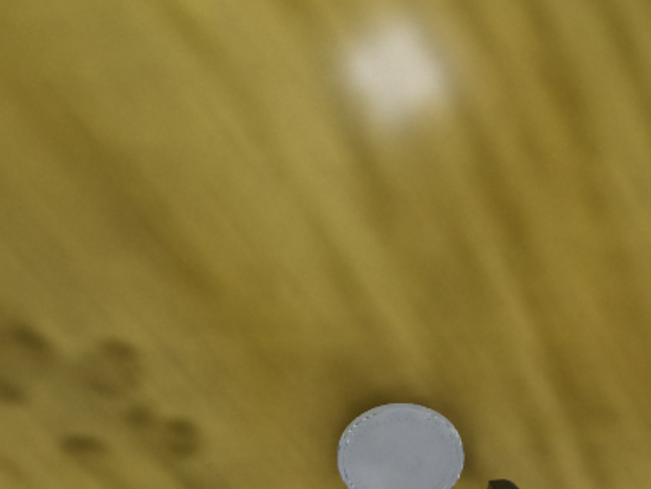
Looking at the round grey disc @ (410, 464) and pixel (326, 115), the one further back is the round grey disc @ (410, 464).
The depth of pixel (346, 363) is 12 cm.
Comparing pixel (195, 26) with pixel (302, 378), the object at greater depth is pixel (302, 378).
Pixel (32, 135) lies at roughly 11 cm from the camera.
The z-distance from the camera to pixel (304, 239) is 11 cm.
